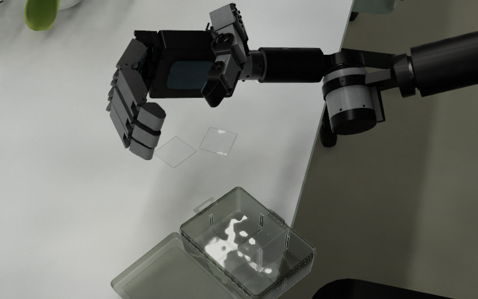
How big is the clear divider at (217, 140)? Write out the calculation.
Actual span ~ 4.8 cm
Opposite edges: (204, 137), (232, 145)
Span in the image = sqrt((232 - 204)**2 + (145 - 137)**2) = 29 px
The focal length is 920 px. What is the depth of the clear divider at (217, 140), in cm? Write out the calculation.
Depth = focal length * actual span / span in the image = 920 * 4.8 / 29 = 152.3 cm
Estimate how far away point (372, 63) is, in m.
2.587
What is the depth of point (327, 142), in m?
2.447
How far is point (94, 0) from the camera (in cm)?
171.8
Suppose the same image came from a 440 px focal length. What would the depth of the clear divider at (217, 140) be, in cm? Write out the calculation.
Depth = focal length * actual span / span in the image = 440 * 4.8 / 29 = 72.8 cm
